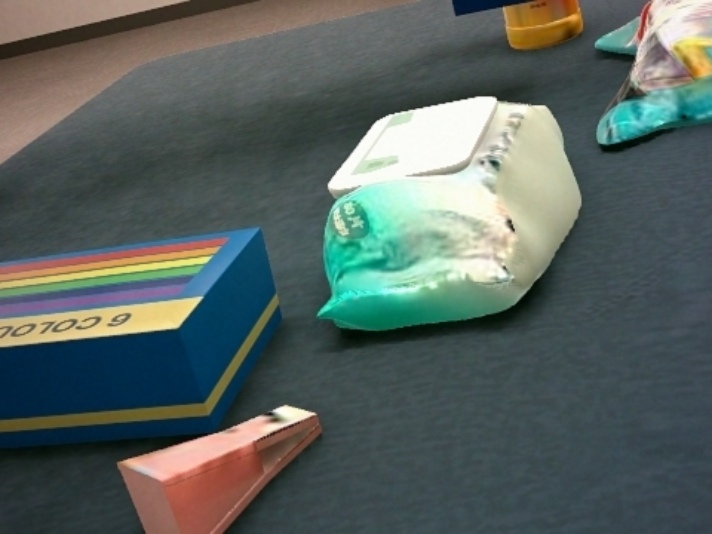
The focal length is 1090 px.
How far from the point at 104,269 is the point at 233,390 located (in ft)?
0.31

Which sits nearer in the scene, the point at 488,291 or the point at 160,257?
the point at 488,291

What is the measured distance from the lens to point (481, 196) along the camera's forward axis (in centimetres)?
49.1

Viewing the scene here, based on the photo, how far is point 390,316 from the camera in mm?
486

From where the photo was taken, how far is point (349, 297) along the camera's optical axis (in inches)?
18.94

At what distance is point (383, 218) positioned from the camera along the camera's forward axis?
0.49 metres

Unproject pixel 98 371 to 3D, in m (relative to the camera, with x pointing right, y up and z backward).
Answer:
(-0.106, -0.043, -0.450)

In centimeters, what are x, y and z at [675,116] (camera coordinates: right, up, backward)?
(18.4, 8.7, -63.0)

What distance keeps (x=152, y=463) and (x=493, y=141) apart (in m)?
0.25

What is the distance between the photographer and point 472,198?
49.1cm

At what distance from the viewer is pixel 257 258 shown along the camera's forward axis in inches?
19.90

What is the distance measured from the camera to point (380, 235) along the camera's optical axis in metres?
0.49

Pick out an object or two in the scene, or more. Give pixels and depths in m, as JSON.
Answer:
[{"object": "wet wipes pack", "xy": [509, 205], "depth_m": 0.495}, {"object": "blue box", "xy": [186, 346], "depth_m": 0.434}, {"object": "pink block", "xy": [202, 484], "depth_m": 0.376}]

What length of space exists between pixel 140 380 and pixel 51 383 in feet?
0.14

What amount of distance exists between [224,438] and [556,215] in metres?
0.21

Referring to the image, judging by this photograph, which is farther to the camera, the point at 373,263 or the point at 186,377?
the point at 373,263

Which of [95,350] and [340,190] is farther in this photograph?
[340,190]

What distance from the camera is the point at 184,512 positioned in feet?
1.21
